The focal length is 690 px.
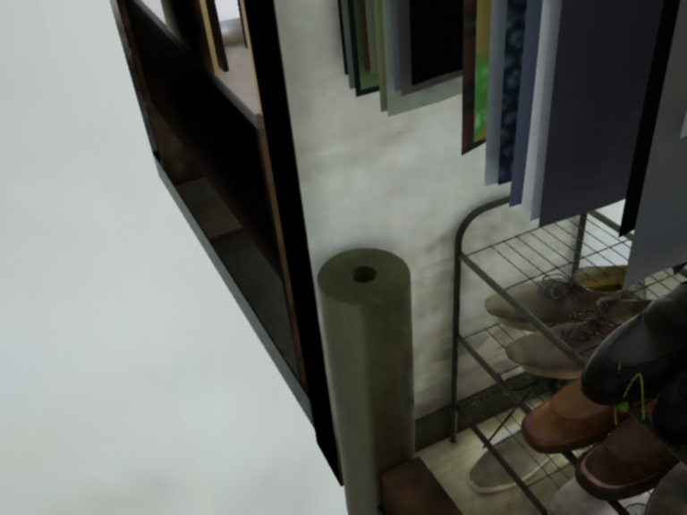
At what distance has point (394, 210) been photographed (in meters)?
1.11

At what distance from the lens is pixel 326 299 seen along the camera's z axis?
1.02m

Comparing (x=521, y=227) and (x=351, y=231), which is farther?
(x=521, y=227)

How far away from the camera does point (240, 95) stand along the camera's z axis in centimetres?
122.7

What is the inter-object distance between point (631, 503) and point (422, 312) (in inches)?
19.18

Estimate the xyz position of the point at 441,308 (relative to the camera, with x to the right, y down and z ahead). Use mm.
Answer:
(184, 95, 1295)

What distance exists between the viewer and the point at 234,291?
1932mm

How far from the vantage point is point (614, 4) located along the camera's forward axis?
52.4 centimetres

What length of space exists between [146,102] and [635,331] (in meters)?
1.82

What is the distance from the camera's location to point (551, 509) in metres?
1.20

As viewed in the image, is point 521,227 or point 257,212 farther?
point 257,212

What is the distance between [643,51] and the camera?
0.56 meters

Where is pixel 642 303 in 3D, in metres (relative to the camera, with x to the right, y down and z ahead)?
(0.538, 0.083, 1.242)

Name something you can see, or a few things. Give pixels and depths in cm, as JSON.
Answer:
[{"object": "rolled mat", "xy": [378, 407], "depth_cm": 113.1}, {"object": "shoe rack", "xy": [465, 259], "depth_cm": 119.0}]

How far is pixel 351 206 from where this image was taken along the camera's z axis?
3.518 ft

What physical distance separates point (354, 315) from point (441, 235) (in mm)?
270

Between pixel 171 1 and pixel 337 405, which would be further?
pixel 171 1

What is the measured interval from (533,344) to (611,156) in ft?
2.15
